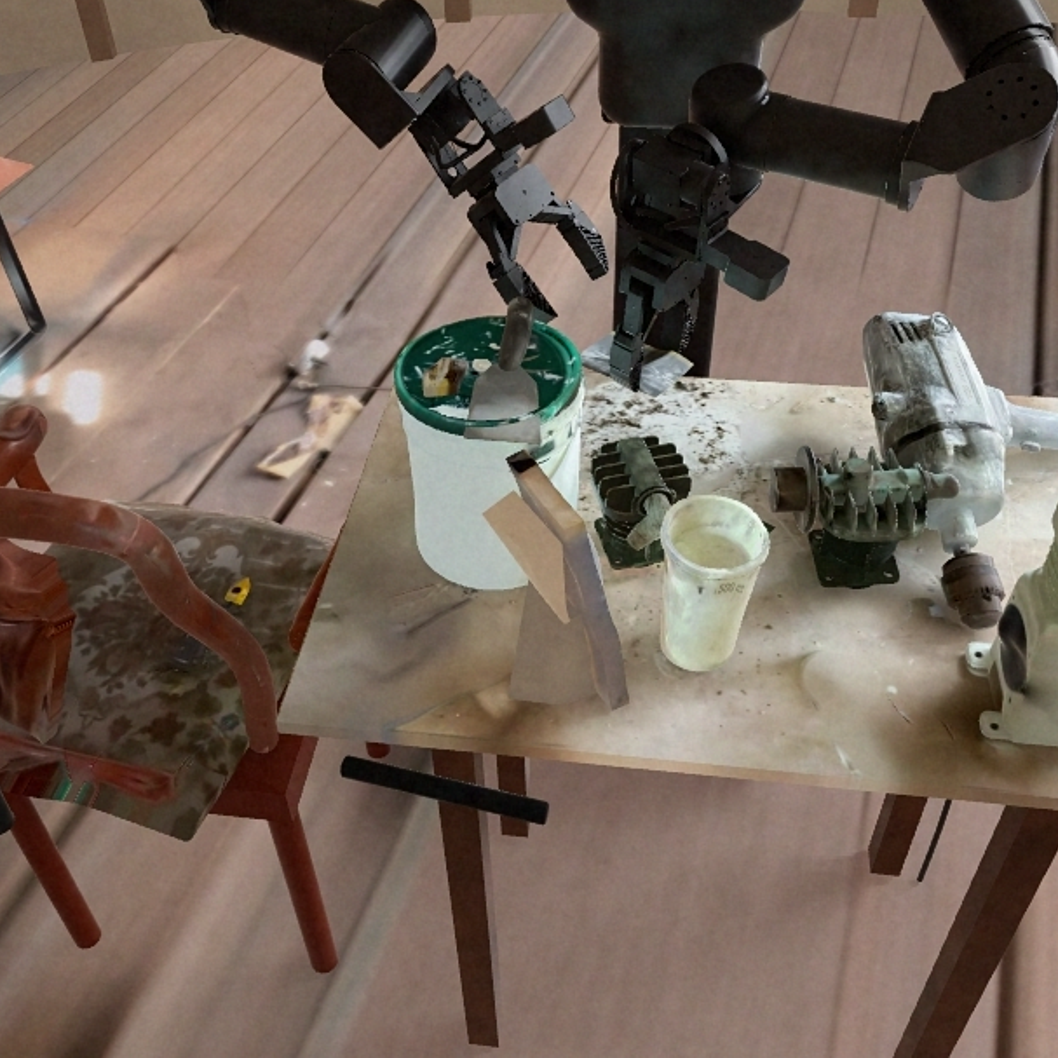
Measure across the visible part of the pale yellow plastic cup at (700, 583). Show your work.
Real size: about 8.3 cm
Opposite edges: (664, 583), (754, 583)
Size in the image = 754 - 664 = 90 px
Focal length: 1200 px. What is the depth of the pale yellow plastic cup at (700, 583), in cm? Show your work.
Distance from the camera = focal length * real size / size in the image = 1200 * 8.3 / 90 = 110.7 cm
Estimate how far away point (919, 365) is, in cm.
128.8
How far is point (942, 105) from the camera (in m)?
1.06
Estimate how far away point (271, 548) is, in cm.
176.7
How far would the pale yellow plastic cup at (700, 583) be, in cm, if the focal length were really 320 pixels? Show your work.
Distance from the camera = focal length * real size / size in the image = 320 * 8.3 / 90 = 29.5 cm
